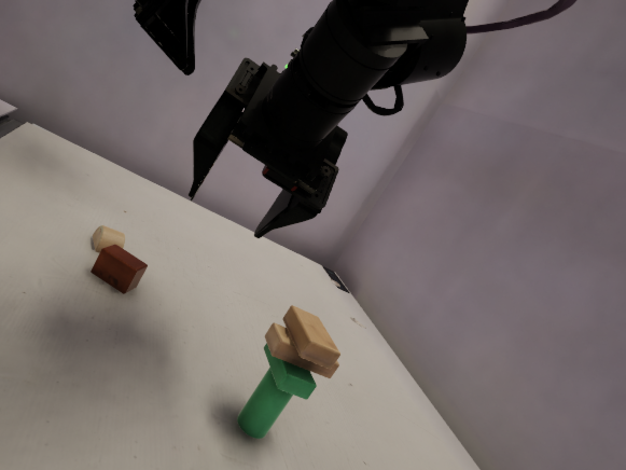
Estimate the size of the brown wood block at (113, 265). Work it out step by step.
Physical size: about 5.1 cm
Edge pixels: (98, 255), (138, 281)
Size in pixels = sqrt((138 - 98)^2 + (281 - 255)^2) = 48 px
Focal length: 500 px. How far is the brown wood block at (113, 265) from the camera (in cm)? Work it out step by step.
Distance = focal length * physical size / size in pixels = 500 * 5.1 / 48 = 53.1 cm
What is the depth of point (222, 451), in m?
0.398
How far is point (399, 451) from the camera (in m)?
0.557
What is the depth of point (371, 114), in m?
1.073
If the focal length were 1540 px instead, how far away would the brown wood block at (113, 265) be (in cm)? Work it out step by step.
Distance = focal length * physical size / size in pixels = 1540 * 5.1 / 48 = 163.6 cm
